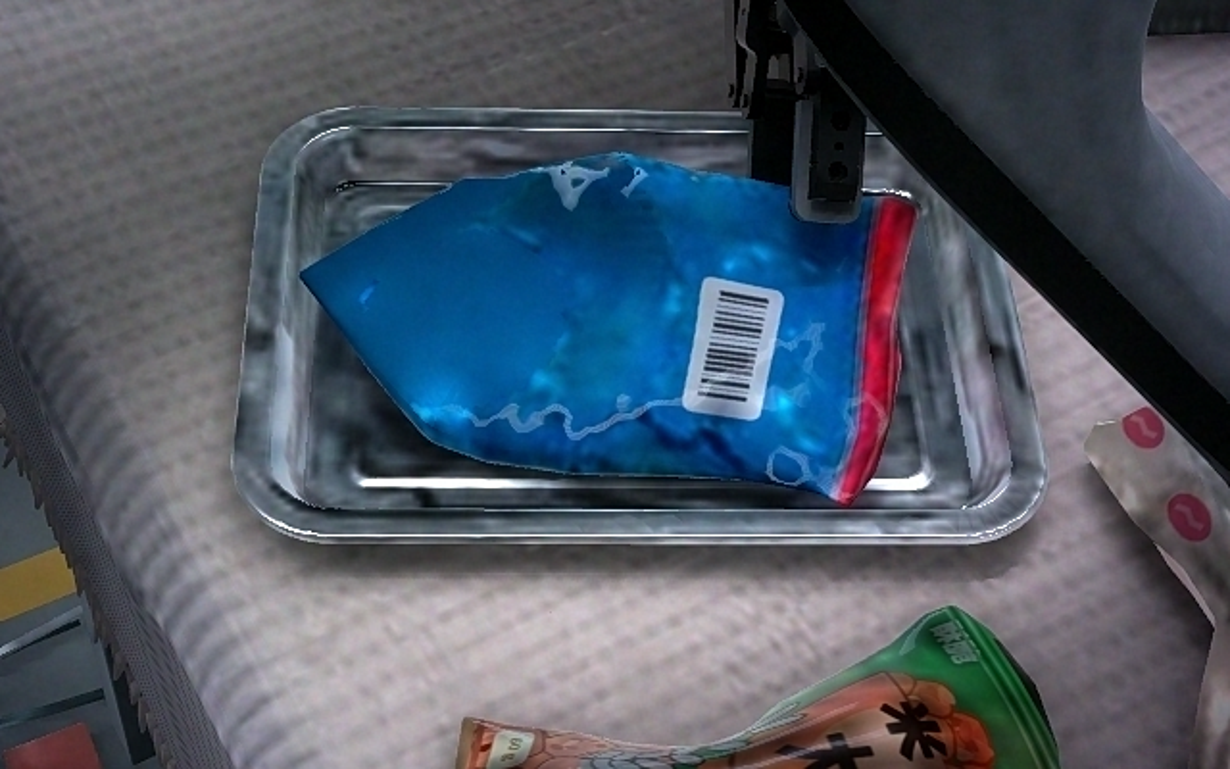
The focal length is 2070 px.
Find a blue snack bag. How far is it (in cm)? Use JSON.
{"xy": [637, 312], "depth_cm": 66.0}
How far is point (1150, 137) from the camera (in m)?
0.374
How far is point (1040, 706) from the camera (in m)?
0.583
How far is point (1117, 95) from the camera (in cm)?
35.6
